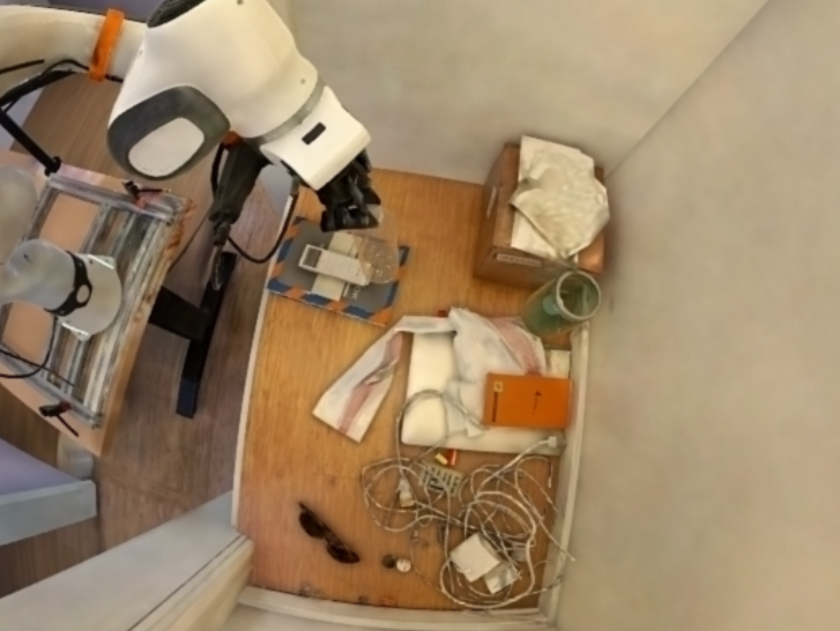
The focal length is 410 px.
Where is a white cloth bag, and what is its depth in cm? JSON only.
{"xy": [368, 388], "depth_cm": 71.0}
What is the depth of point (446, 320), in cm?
73.5
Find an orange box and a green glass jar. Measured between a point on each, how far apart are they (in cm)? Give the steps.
Orange box: pixel (516, 397), depth ≈ 72.2 cm
Green glass jar: pixel (539, 314), depth ≈ 70.4 cm
Offset across the image ≈ 15.6 cm
Depth offset = 72.2 - 70.4 = 1.8 cm
Total distance = √(offset across the image² + depth offset²) = √(15.6² + 1.8²) = 15.7 cm
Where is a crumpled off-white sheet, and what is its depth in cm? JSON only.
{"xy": [575, 222], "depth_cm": 65.4}
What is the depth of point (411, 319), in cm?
72.4
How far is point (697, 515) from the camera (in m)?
0.373
